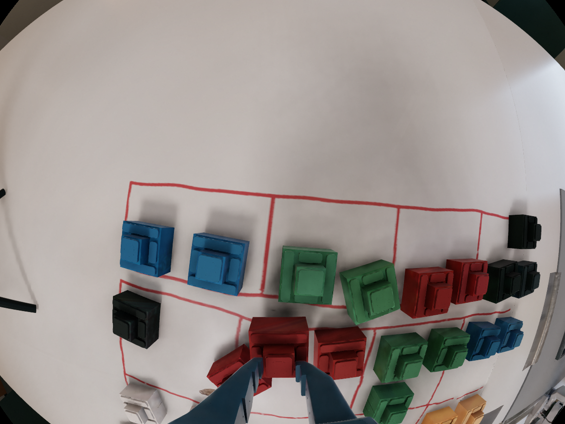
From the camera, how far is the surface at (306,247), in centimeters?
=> 14.7
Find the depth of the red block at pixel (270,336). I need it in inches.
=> 4.3
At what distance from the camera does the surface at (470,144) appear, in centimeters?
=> 15.6
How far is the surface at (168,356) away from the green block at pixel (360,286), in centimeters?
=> 15.5
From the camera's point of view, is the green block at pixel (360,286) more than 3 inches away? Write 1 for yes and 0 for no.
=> 1
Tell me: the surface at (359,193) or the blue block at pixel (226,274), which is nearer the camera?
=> blue block at pixel (226,274)
